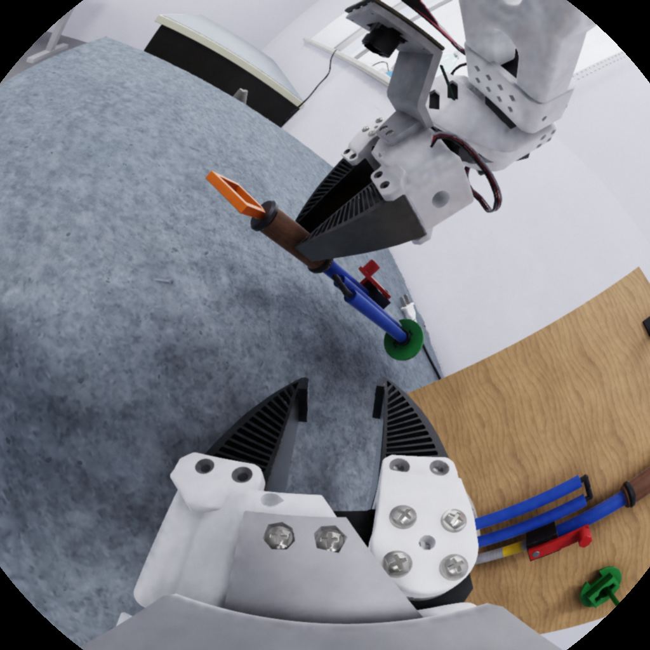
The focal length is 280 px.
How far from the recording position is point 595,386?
0.425 feet

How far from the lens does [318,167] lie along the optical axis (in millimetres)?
464

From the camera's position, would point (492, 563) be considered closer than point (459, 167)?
No

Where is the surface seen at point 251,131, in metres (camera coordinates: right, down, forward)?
(-0.105, -0.275, 0.322)

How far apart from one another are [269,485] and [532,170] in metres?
0.562

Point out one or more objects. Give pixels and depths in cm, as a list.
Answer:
- green disc [419, 338]: 21.7 cm

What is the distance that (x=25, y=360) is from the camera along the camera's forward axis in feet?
0.204

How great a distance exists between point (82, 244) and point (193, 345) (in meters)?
0.083

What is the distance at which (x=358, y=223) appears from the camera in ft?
0.419

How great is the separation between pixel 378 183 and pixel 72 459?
17.1cm

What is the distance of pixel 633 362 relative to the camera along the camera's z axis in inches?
4.32

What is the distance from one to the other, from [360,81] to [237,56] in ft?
1.431

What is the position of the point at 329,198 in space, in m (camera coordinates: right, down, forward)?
(0.003, -0.074, 0.152)

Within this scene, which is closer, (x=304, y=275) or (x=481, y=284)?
(x=304, y=275)

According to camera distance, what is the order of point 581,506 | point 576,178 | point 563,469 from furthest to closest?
point 576,178 → point 563,469 → point 581,506

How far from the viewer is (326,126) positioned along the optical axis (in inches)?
28.97

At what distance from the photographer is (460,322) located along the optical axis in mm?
410

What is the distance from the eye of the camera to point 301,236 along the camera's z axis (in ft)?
0.506
